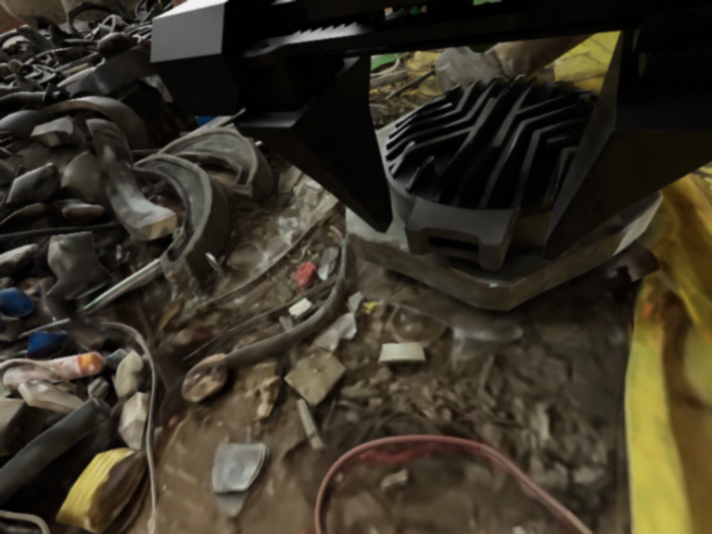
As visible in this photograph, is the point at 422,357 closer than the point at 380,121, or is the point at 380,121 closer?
the point at 422,357

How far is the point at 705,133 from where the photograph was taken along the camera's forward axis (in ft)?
0.205

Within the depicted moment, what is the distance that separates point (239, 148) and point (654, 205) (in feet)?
0.984

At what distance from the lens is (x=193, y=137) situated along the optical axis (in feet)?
1.123

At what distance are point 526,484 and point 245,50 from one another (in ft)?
0.640

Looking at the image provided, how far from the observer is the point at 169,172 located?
12.23 inches

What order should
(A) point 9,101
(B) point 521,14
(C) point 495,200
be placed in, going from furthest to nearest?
1. (A) point 9,101
2. (C) point 495,200
3. (B) point 521,14

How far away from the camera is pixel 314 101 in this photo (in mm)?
115

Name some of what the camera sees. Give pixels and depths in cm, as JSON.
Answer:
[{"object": "tan oval knob", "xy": [202, 375], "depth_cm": 21.4}, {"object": "dark angular fragment", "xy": [64, 261], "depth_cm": 27.8}, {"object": "white chip", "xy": [413, 351], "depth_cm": 19.1}, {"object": "dark grey curved bracket", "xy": [197, 189], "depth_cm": 29.1}, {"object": "bluish chip", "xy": [237, 472], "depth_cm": 17.3}]

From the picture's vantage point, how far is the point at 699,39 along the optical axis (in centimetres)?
6.8

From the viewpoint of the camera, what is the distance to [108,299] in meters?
0.271

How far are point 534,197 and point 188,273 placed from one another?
22.9cm

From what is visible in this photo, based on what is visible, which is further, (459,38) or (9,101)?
(9,101)

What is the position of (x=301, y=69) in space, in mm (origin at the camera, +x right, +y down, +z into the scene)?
(-17, -63, 111)

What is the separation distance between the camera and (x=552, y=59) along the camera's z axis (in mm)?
302

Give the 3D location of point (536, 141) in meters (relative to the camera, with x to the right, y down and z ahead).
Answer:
(0.084, -0.059, 0.161)

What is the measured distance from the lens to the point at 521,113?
0.177 m

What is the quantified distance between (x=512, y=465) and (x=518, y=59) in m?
0.313
